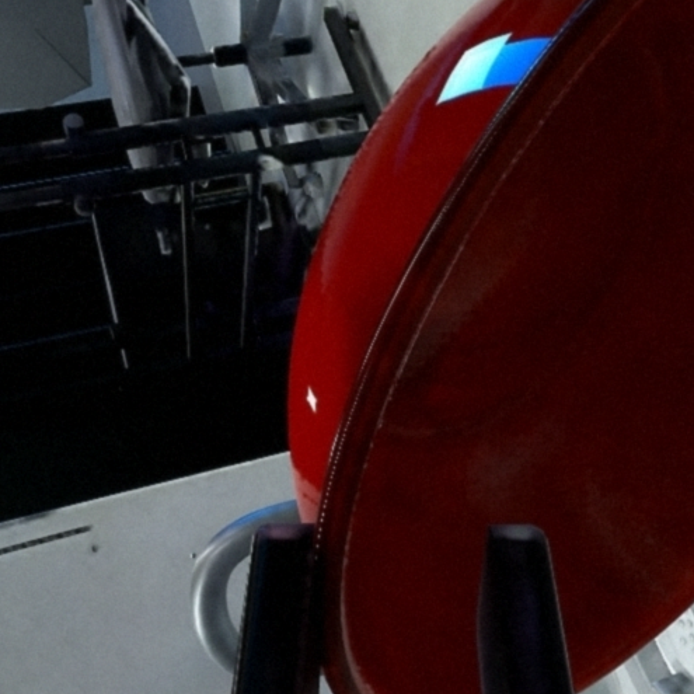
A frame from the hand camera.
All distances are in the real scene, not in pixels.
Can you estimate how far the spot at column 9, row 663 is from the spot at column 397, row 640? 452 millimetres.
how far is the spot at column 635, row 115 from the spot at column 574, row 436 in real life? 73 millimetres.
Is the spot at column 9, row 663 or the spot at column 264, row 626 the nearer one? The spot at column 264, row 626.
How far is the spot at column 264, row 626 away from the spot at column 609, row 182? 130 millimetres.
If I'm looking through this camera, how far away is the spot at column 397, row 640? 154 millimetres.
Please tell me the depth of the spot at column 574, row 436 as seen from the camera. 208 millimetres.
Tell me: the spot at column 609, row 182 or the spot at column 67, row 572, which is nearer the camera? The spot at column 609, row 182.
